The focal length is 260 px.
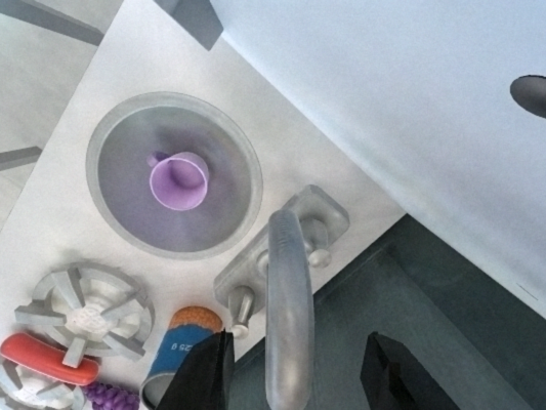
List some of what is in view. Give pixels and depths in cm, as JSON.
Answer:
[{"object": "purple cup", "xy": [174, 191], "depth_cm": 27.3}, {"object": "tap handle", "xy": [239, 315], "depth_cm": 22.5}, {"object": "red sausage", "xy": [38, 357], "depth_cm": 28.4}, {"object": "spout", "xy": [281, 376], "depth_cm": 9.9}]

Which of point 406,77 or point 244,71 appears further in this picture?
point 244,71

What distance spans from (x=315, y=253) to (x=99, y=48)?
0.748 ft

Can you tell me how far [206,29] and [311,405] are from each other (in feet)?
1.07

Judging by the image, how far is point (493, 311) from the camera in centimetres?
19.5

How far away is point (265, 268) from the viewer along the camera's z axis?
0.25 meters

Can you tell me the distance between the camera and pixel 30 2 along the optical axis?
40.7 centimetres

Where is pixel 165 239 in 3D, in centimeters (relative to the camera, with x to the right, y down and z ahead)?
(-11.6, 3.7, 27.0)

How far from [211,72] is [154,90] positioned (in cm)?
5.0

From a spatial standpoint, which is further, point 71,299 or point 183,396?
point 71,299

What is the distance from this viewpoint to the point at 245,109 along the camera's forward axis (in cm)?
21.3

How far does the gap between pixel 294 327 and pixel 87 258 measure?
0.26 meters

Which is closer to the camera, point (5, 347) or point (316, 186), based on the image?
point (316, 186)

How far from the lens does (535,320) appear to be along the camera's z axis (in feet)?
0.57

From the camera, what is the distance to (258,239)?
0.25m

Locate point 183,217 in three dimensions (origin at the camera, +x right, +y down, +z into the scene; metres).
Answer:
(-0.103, 0.015, 0.291)

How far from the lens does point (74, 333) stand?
0.972 feet

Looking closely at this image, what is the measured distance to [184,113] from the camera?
231 mm
